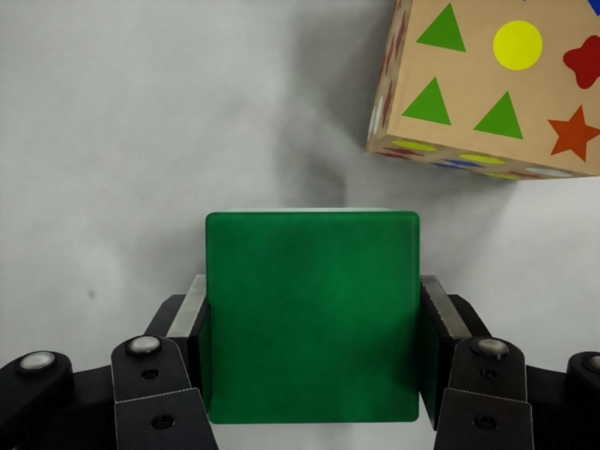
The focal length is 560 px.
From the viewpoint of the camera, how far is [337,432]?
0.645 feet

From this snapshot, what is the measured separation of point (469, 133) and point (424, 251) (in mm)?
63

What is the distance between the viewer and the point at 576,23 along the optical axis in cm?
13.6

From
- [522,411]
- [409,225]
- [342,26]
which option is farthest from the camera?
[342,26]

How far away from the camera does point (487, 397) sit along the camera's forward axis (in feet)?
0.271

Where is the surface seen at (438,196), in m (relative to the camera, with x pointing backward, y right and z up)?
(-0.192, 0.047, 0.010)

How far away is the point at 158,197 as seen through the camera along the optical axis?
0.193m

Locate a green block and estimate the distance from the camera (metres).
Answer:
[323, 322], 0.130 metres

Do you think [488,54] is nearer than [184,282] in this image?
Yes

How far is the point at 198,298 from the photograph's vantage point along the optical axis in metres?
0.133

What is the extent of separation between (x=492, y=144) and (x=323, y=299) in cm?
5.6

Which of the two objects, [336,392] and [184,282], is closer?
[336,392]

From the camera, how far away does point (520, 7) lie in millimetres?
136

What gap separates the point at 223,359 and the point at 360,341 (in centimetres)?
3.2

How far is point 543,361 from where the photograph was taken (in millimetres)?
194

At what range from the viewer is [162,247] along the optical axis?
0.637 feet

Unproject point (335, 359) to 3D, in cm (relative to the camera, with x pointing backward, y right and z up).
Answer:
(-13.0, 0.8, -3.1)

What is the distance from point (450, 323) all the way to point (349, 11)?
0.117 m
